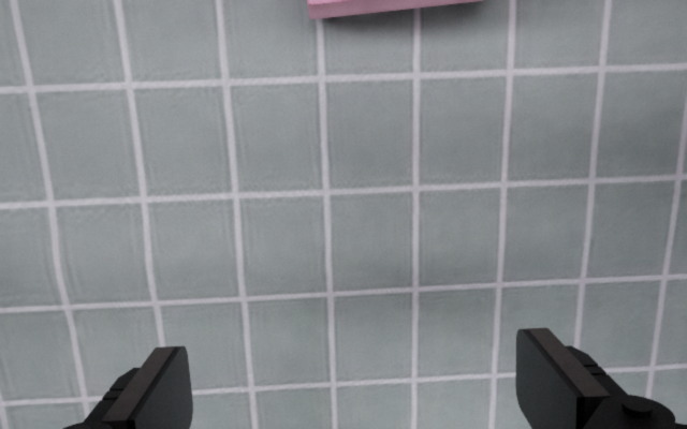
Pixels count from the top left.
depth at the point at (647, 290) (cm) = 26.5
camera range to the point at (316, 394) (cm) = 27.3
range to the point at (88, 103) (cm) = 23.0
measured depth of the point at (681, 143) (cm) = 24.6
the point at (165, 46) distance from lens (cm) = 22.6
